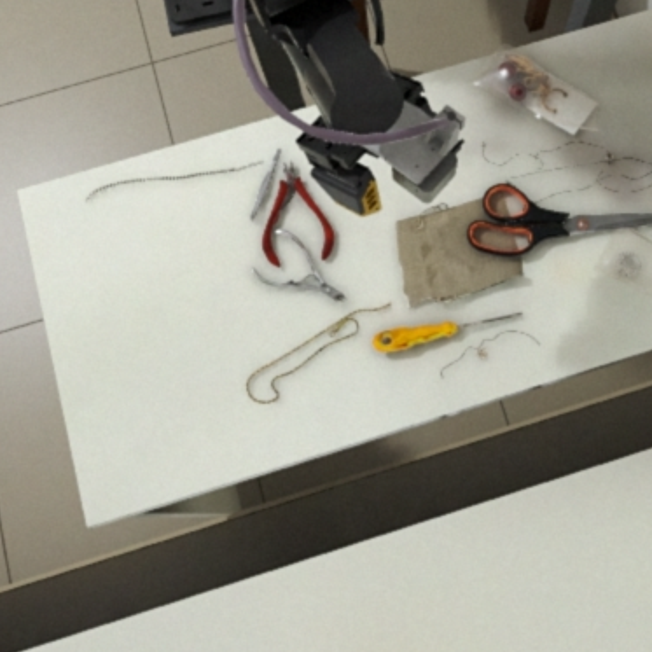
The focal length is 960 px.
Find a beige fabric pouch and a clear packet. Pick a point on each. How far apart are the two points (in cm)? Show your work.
Beige fabric pouch: pixel (443, 256), depth ≈ 104.1 cm
Clear packet: pixel (572, 105), depth ≈ 108.1 cm
Difference in the image plane ≈ 22.2 cm
Depth difference = 108.1 - 104.1 = 4.0 cm
Total distance = √(difference in the image plane² + depth difference²) = √(22.2² + 4.0²) = 22.6 cm
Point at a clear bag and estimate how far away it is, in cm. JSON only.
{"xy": [630, 268], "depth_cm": 102.7}
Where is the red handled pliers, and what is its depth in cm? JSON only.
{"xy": [301, 189], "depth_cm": 106.0}
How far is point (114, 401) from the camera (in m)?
1.00
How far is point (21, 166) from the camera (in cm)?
187.4
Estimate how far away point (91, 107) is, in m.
1.91
